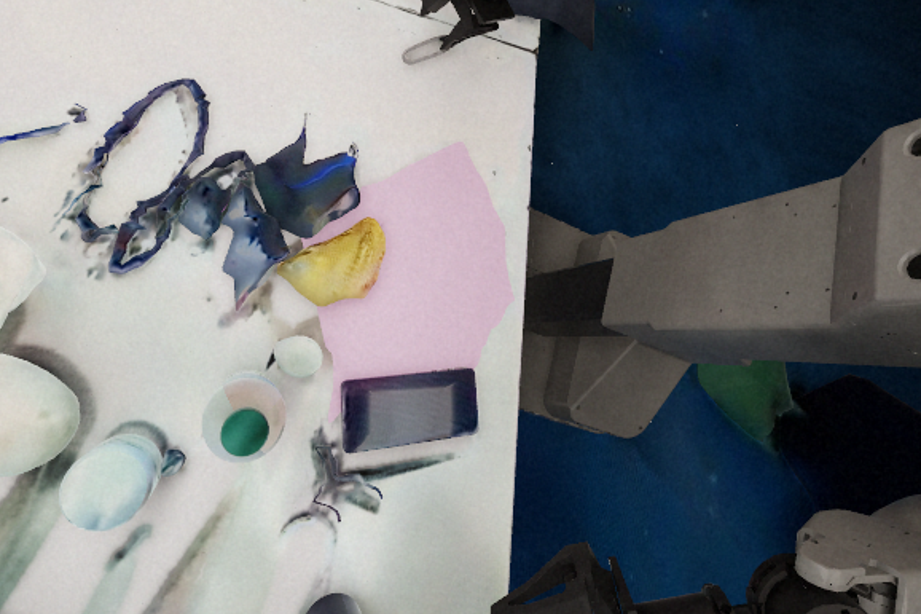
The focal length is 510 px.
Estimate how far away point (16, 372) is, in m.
0.448
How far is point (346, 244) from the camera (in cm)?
60.9
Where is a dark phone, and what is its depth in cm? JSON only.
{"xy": [389, 418], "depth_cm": 60.8}
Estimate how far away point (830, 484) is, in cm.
173.8
